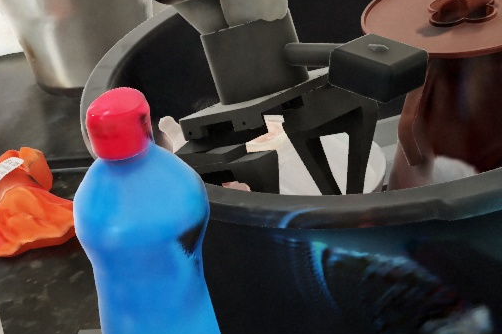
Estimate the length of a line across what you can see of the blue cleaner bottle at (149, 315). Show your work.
Real span ~ 5.6 cm
Edge pixels: (101, 323), (212, 306)
Apparent span = sqrt((212 - 101)**2 + (323 - 306)**2) = 112 px
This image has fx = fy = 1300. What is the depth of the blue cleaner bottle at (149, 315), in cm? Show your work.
Distance from the camera = focal length * real span / apparent span = 1300 * 5.6 / 112 = 65.0 cm
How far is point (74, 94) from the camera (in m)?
1.211
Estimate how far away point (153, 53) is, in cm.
95.3
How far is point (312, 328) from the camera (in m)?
0.765
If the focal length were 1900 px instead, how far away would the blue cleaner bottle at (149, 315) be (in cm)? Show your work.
Distance from the camera = focal length * real span / apparent span = 1900 * 5.6 / 112 = 95.0 cm
